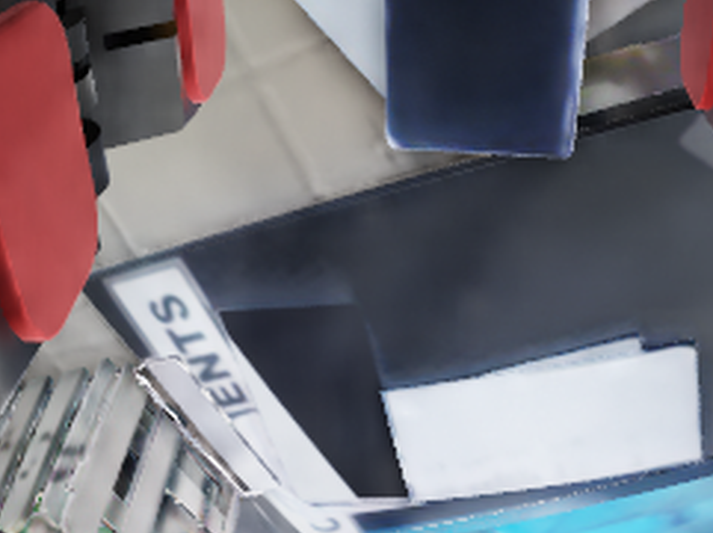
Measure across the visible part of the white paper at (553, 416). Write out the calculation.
Actual size ≈ 16.0 cm
Endpoints: (393, 443), (697, 392)
Apparent size = √((697 − 393)² + (443 − 392)²) = 308 px
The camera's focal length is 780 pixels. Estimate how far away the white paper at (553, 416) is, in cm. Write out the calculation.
Distance from the camera = focal length × actual size ÷ apparent size = 780 × 16.0 ÷ 308 = 40.5 cm
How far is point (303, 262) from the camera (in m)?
0.338
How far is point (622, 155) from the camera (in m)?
0.303
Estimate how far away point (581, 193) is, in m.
0.314
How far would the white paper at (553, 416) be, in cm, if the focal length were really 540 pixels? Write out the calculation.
Distance from the camera = focal length × actual size ÷ apparent size = 540 × 16.0 ÷ 308 = 28.1 cm
